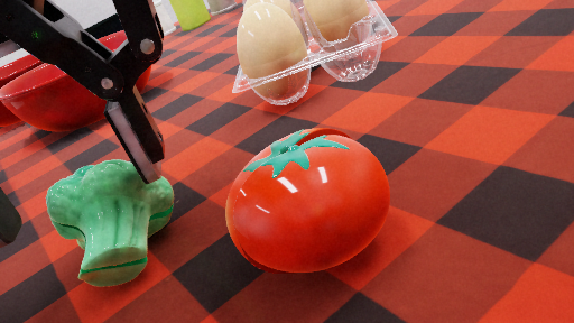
**Question:** For this photo, is the red tomato seen at 287,200 or the clear egg carton seen at 364,44 closer to the camera?
**Answer:** red tomato

**Question:** distance from camera to pixel 177,154 (mm)?
**Answer:** 344

**Question:** What's the as-the-crow-flies distance from the clear egg carton seen at 364,44 to the red tomato seen at 287,200 (mm)?
**Answer:** 178

**Question:** Determine whether pixel 357,176 is located at a distance greater than 220 millimetres from the camera. Reply YES or NO.
**Answer:** NO

**Question:** Depth estimate for pixel 126,250, please. (in mm)
**Answer:** 214

**Question:** What's the depth of pixel 39,51 in this frame (mm)?
**Answer:** 181

